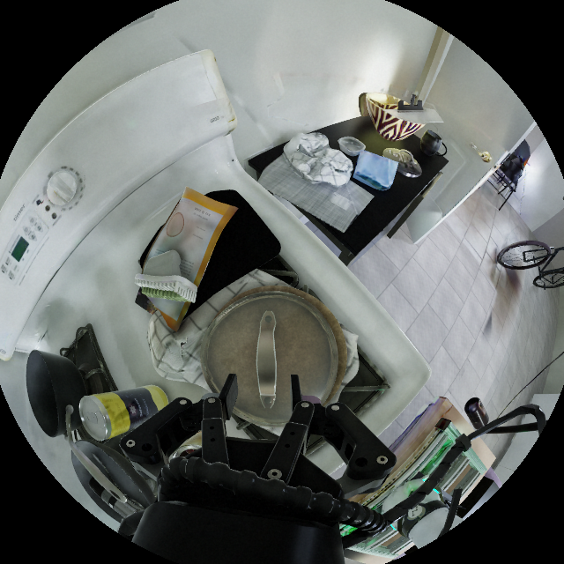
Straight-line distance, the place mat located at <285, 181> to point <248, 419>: 60 cm.
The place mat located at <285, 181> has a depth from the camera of 57 cm.
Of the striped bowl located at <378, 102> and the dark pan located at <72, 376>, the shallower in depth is the dark pan.
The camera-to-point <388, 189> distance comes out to 58 cm.
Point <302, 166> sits 55 cm from the camera.
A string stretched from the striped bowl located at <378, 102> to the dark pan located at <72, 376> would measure 134 cm.
